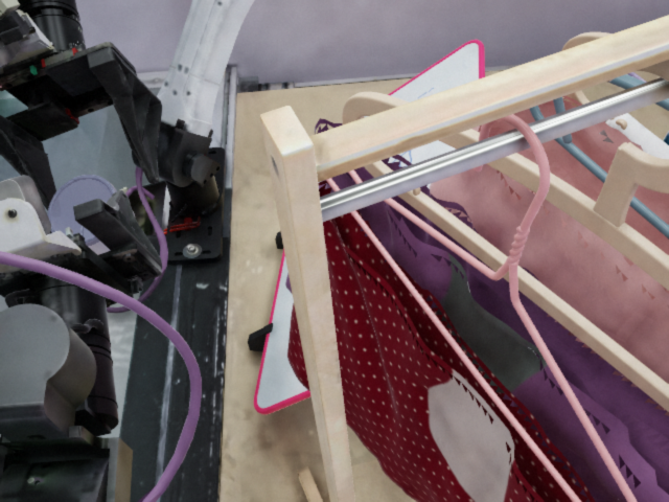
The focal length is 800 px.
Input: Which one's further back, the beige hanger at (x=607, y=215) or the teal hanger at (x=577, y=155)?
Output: The teal hanger, it's more distant.
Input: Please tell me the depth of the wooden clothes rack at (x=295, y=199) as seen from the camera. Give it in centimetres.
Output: It's about 29 centimeters away.
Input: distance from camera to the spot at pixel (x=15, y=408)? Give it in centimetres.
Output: The depth is 45 centimeters.
